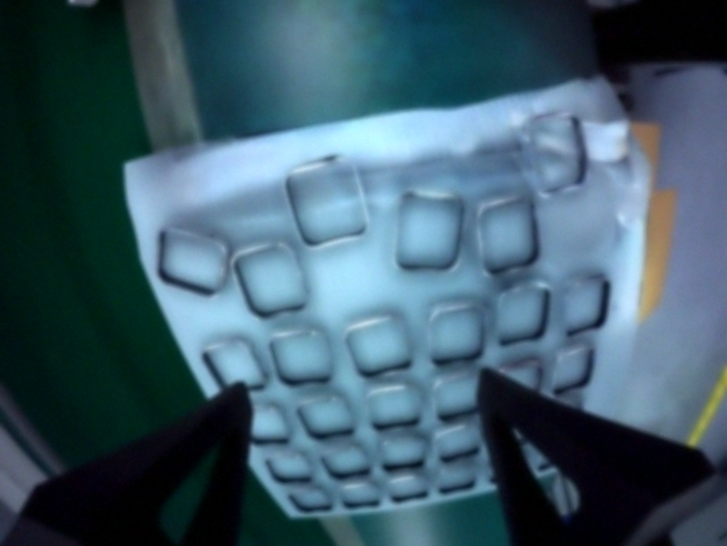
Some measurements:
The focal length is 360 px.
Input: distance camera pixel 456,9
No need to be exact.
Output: about 17 cm
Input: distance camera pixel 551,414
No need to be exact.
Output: about 7 cm
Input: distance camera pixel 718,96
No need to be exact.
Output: about 73 cm
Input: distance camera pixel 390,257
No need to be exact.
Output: about 20 cm
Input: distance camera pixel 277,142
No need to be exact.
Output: about 18 cm
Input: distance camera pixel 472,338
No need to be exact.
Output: about 23 cm
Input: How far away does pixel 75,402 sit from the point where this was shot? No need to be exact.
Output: about 32 cm
